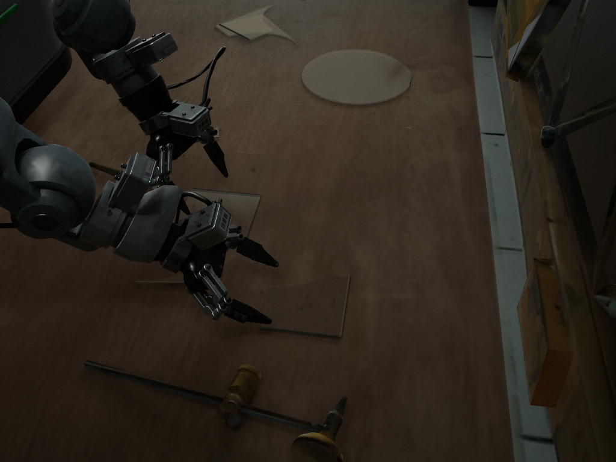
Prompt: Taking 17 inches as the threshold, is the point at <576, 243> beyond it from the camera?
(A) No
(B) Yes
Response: (B)

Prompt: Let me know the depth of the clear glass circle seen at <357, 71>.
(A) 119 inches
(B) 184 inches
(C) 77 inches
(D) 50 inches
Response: (D)

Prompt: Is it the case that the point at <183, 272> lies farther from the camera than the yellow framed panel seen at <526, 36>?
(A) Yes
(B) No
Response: (B)

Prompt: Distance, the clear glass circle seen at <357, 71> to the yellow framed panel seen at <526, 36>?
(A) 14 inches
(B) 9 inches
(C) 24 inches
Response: (A)

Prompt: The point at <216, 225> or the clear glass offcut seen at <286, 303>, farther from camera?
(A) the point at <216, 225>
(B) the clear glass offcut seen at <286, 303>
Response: (B)

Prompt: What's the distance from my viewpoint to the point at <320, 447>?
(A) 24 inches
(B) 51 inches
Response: (A)

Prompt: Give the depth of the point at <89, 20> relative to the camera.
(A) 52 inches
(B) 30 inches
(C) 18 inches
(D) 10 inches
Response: (B)

